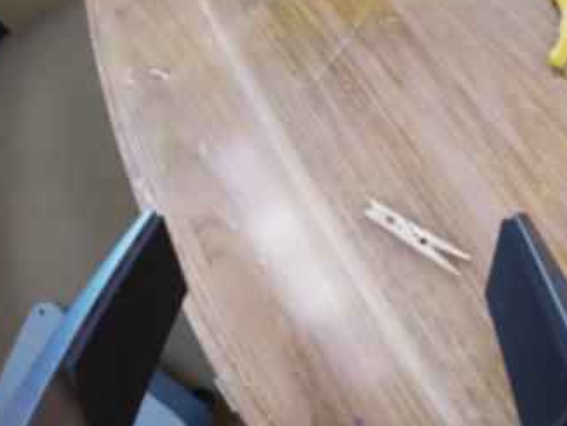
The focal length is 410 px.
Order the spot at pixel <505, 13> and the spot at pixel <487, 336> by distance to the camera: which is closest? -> spot at pixel <487, 336>
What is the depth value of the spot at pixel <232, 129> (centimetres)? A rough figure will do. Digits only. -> 29
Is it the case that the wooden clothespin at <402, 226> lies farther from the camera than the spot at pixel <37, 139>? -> no
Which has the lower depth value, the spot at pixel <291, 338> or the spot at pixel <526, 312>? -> spot at pixel <526, 312>
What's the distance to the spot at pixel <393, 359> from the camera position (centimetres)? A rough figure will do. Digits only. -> 24
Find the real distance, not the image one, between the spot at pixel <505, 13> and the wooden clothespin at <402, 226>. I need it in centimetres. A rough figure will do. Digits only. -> 21
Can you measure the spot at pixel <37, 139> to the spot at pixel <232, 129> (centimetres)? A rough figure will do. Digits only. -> 148
